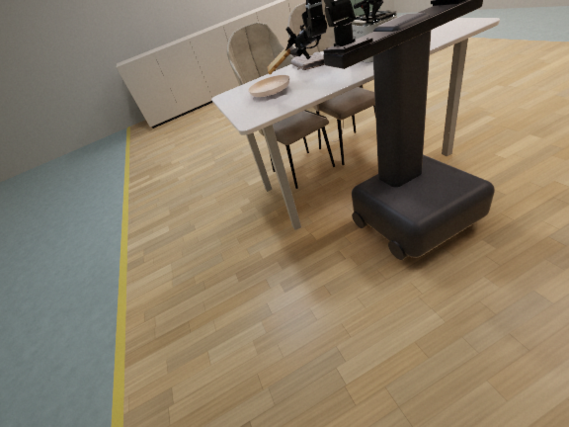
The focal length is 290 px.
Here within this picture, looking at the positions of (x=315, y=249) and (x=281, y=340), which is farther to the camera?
(x=315, y=249)

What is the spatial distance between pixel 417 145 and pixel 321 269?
0.745 metres

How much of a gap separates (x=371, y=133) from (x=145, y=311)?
6.856 ft

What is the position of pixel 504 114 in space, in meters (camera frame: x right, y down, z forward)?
(1.554, -0.707, 2.164)

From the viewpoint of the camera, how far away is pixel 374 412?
39.91 inches

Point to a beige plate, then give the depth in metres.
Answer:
[270,84], 1.598 metres

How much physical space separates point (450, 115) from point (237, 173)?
1.575 m

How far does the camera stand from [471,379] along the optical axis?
1.030 metres

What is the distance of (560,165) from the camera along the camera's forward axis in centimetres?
167.0

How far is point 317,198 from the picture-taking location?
1.959 m

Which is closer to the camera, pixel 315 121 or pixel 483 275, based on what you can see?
pixel 483 275

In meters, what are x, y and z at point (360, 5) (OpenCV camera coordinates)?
(0.350, -0.983, 1.390)

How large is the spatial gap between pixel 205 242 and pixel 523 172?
1905mm

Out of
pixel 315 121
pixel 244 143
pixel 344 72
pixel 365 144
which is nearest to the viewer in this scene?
pixel 344 72

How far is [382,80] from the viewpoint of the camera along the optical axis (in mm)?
1181

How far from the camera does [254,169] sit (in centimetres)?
245.3

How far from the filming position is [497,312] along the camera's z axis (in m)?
1.172

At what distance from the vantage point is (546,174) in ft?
5.397
